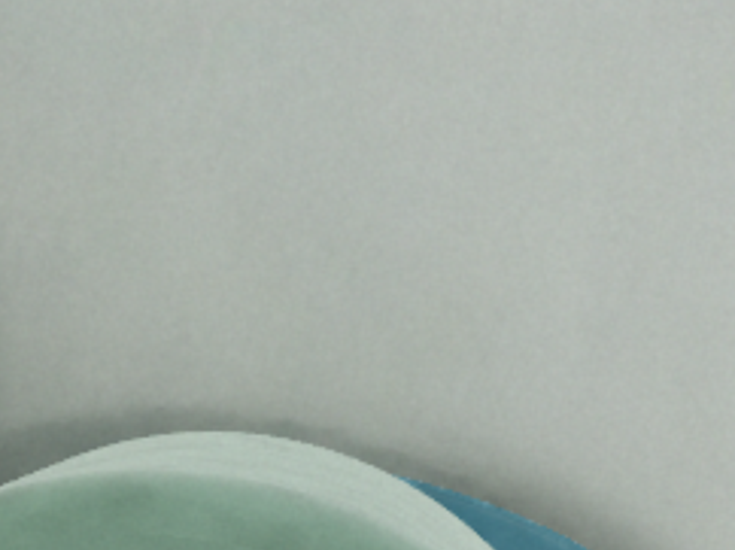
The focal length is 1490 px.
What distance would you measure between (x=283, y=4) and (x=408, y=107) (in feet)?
0.08

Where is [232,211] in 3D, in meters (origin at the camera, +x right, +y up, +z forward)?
(-0.019, 0.009, 0.213)

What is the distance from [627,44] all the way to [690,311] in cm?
4.1

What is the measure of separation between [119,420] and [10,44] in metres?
0.06

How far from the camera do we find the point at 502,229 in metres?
0.22

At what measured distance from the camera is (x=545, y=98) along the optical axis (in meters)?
0.22

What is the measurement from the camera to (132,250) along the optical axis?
0.691 ft

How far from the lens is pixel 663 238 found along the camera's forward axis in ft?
0.72

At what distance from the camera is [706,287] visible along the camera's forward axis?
219mm

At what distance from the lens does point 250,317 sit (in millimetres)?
211

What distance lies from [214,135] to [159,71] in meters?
0.01

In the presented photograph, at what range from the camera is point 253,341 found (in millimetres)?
210

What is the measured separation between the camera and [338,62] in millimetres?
220

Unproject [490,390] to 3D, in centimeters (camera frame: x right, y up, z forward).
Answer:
(1.7, -1.6, 21.2)

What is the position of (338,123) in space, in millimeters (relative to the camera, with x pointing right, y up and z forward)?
(-4, 22, 218)

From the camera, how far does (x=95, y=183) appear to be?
0.21 m
